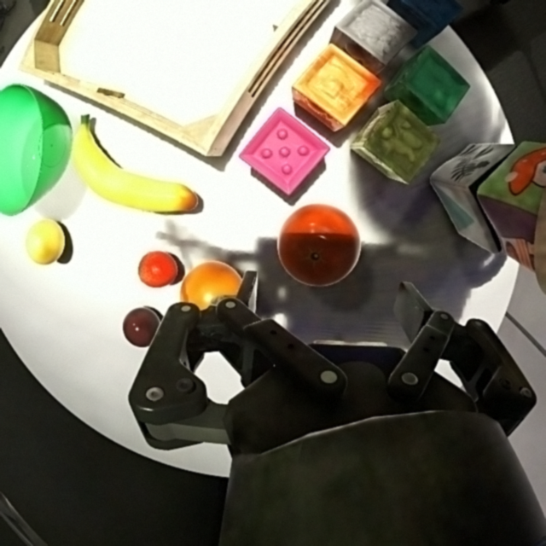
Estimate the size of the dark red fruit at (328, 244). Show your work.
Actual size ≈ 7.0 cm
Edge pixels: (277, 244), (360, 244)
Size in the image = 360 - 277 = 83 px
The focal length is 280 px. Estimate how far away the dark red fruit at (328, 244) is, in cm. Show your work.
Distance = focal length * actual size / size in the image = 280 * 7.0 / 83 = 23.6 cm
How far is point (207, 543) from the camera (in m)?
0.61
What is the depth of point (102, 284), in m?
0.33
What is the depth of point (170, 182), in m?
0.24
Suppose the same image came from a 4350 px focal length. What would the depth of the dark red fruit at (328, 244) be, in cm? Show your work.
Distance = focal length * actual size / size in the image = 4350 * 7.0 / 83 = 366.9 cm
